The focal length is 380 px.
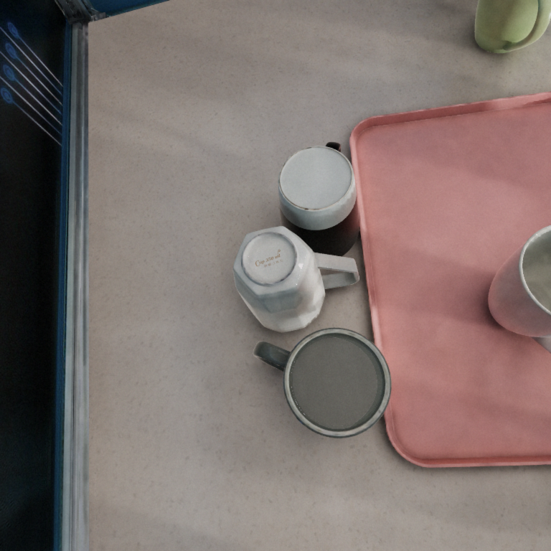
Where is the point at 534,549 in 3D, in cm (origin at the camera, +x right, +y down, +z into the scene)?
(21.5, 22.7, 31.6)

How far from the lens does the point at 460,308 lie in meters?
0.382

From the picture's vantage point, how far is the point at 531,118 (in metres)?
0.436

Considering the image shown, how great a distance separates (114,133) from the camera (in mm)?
526

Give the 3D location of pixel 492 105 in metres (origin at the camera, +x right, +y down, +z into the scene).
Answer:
(0.251, -0.196, 0.441)

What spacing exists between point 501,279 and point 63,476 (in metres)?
0.479

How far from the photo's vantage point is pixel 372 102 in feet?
1.571

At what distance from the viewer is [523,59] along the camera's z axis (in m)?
0.466

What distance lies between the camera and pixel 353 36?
0.518 m

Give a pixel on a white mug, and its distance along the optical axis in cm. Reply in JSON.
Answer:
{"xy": [262, 270], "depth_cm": 31.4}

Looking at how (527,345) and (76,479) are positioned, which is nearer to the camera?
(527,345)

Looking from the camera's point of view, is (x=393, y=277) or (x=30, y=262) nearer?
(x=393, y=277)

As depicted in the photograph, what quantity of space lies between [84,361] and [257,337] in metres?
0.214

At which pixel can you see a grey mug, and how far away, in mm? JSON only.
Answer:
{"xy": [356, 377], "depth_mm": 273}

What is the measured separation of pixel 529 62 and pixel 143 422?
61.0cm

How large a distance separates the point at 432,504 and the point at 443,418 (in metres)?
0.073

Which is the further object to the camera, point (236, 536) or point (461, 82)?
point (461, 82)

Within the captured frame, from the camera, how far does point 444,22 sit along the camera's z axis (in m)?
0.502

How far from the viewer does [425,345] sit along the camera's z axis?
0.376m
